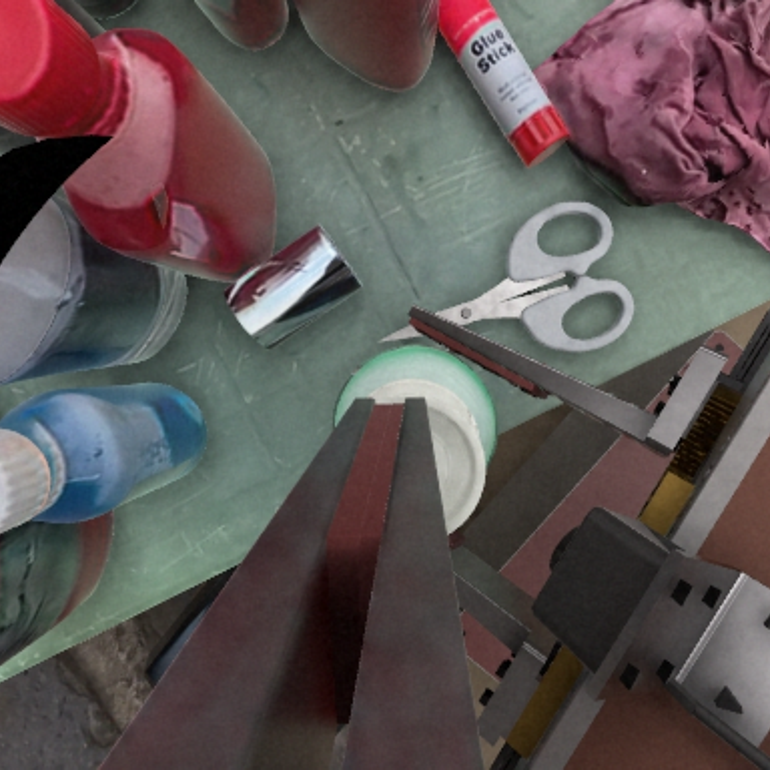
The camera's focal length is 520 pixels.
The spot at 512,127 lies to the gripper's right.
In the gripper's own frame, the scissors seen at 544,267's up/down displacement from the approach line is 2.5 centimetres up.
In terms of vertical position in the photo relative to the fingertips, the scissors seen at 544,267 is further up.
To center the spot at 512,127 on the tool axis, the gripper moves 4.5 centimetres right and 9.0 centimetres up.
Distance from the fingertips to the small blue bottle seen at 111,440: 15.8 centimetres.
